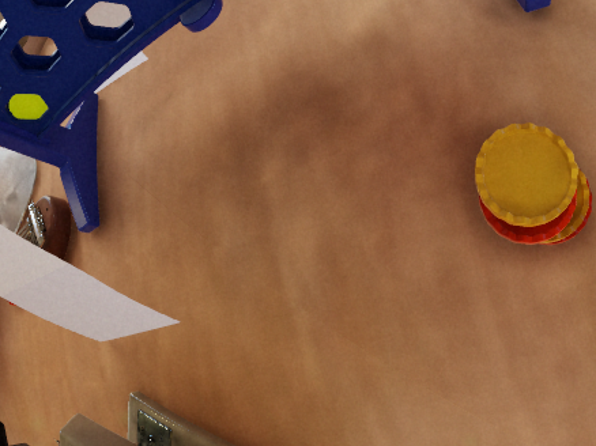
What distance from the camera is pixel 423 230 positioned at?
0.133m

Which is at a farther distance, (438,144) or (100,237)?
(100,237)

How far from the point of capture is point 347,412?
13.5 centimetres

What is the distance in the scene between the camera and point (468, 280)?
123 millimetres

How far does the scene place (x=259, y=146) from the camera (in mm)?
172

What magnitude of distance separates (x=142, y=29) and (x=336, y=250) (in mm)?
129

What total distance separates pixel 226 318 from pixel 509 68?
0.158 meters

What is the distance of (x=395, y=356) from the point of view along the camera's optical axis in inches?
5.13

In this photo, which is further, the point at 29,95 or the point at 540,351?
the point at 29,95

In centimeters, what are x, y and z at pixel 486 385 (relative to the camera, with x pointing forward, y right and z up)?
(11.4, 6.3, -5.7)

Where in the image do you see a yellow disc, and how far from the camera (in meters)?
(510, 172), 0.101 meters

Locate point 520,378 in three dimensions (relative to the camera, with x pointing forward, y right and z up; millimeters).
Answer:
(109, 74, -54)

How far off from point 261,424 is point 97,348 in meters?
0.121

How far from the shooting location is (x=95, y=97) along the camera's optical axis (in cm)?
24.4

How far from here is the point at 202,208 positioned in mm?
182

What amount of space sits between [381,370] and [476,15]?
0.496 feet

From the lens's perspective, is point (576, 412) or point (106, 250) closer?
point (576, 412)

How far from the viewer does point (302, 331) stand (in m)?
0.148
